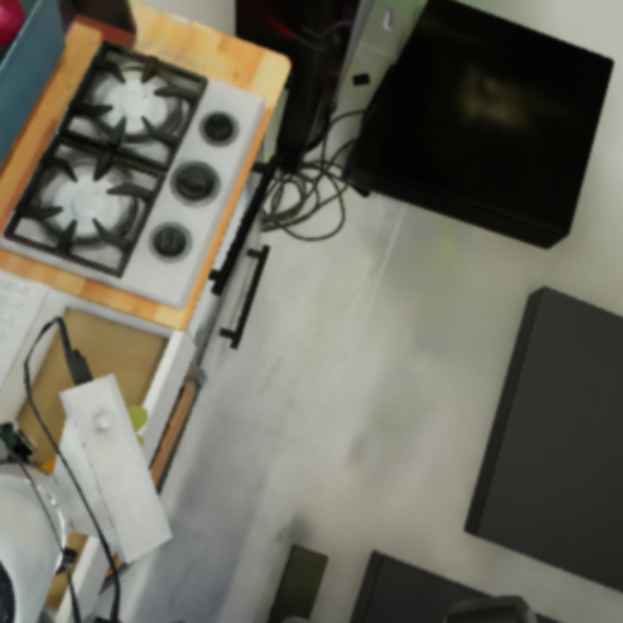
Quick one: the stove knob at x=192, y=187 or the point at x=369, y=548, which is farther out from the camera? Answer in JSON.
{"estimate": "point at x=369, y=548"}

Which is the more faraway one, the point at x=542, y=98 or the point at x=11, y=192? Answer in JSON.
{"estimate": "point at x=542, y=98"}

camera to the point at x=279, y=85 distance pls
Report lengths in metres. Answer in JSON.
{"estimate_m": 0.83}

Distance of the point at x=399, y=400 from the lens (metres)? Answer in JSON.
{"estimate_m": 1.33}

At what distance from the camera does the point at x=282, y=284 appear (metres)? Answer in JSON.
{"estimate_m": 1.36}

